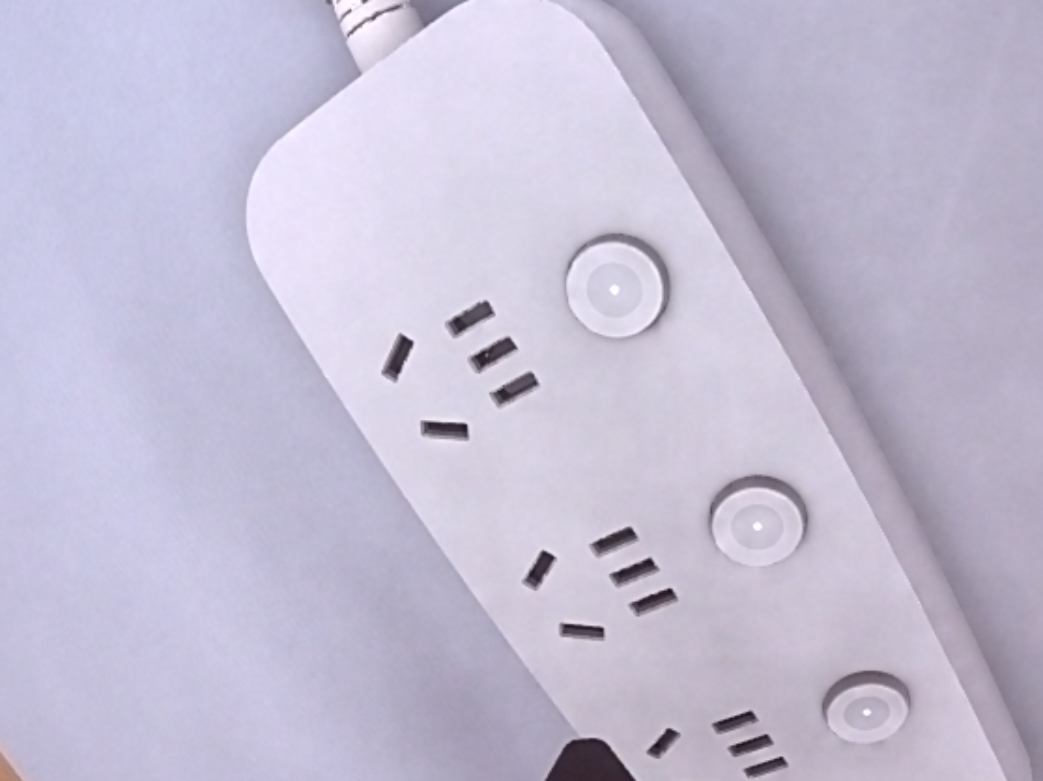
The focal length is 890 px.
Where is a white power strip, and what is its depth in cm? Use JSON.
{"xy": [628, 301], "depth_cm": 12.4}
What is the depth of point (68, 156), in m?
0.18
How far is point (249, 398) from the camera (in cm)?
18.4
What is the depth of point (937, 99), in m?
0.14
